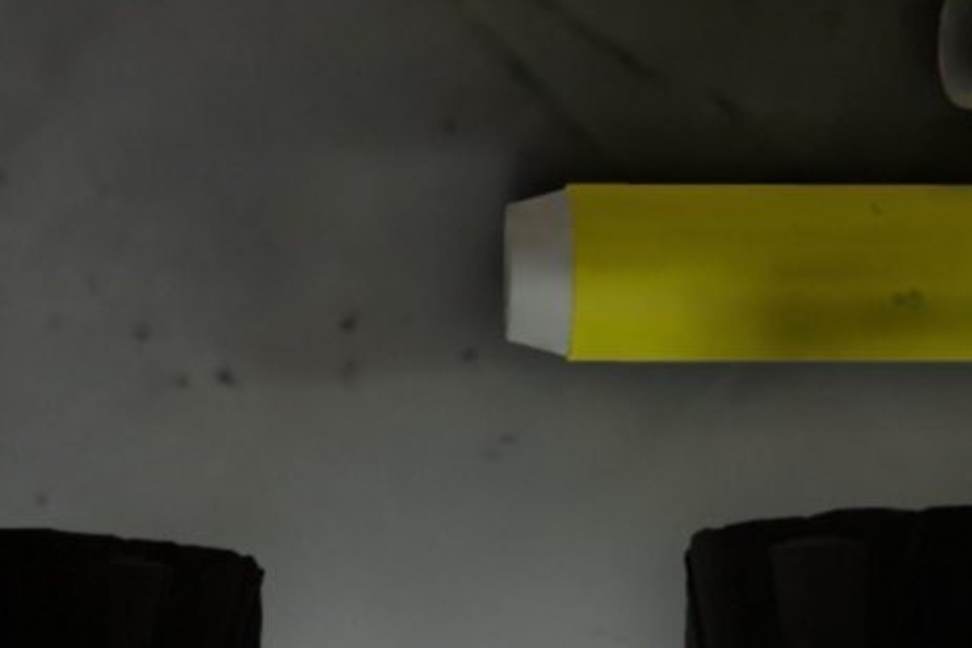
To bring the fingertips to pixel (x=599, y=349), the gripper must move 1 cm to the right, 2 cm up and 2 cm forward.
